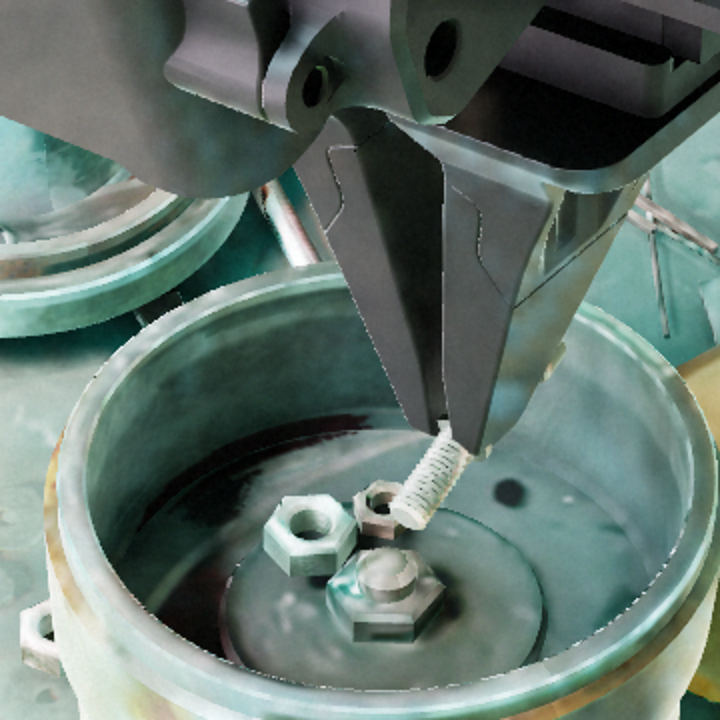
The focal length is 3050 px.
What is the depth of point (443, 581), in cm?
46.2
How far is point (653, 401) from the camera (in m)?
0.455
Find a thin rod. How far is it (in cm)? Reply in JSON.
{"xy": [701, 237], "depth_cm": 58.9}
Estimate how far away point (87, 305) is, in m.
0.546
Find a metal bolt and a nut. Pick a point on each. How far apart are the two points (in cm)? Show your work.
Metal bolt: at (439, 469), depth ≈ 40.8 cm
Nut: at (287, 543), depth ≈ 45.7 cm
Offset across the image ≈ 2.9 cm
Depth offset = 45.7 − 40.8 = 4.9 cm
Distance = √(offset across the image² + depth offset²) = √(2.9² + 4.9²) = 5.7 cm
